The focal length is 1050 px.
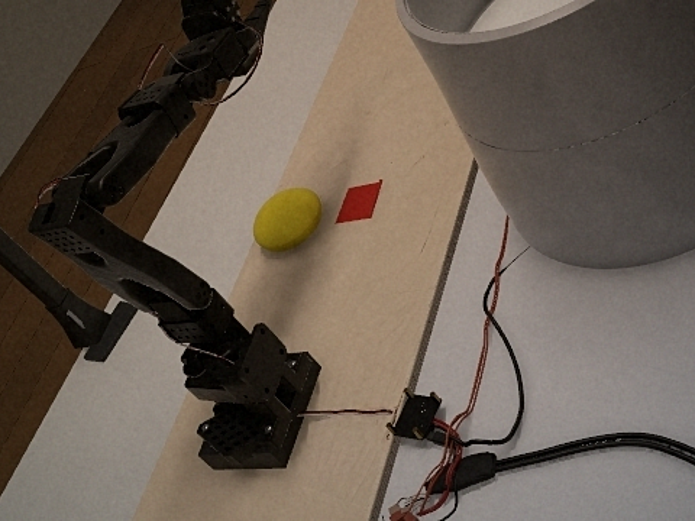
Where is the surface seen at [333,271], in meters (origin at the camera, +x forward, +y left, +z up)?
(0.993, 0.013, -0.010)

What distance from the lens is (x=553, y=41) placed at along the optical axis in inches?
26.87

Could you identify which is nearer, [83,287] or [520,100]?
[520,100]

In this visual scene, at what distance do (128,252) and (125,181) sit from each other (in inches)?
2.06

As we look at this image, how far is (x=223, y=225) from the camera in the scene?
3.842 ft

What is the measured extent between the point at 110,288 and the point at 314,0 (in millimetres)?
714

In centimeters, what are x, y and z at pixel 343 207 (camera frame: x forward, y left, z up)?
(105.1, 0.4, 5.3)

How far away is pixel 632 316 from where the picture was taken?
0.788 m

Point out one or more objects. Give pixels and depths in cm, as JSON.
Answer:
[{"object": "red square", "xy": [362, 206], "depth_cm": 103.6}, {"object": "yellow ball", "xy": [271, 226], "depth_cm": 104.4}, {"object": "power cable", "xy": [516, 459], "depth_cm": 75.2}]

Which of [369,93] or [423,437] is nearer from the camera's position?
[423,437]

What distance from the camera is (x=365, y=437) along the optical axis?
0.832 m

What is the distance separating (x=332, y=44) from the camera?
131.7 centimetres

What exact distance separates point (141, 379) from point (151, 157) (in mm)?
336

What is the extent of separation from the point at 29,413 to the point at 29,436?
7.9cm

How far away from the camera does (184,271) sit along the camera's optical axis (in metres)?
0.814

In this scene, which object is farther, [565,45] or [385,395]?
[385,395]

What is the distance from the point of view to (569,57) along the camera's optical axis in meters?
0.690

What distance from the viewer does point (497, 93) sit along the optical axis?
2.404 feet
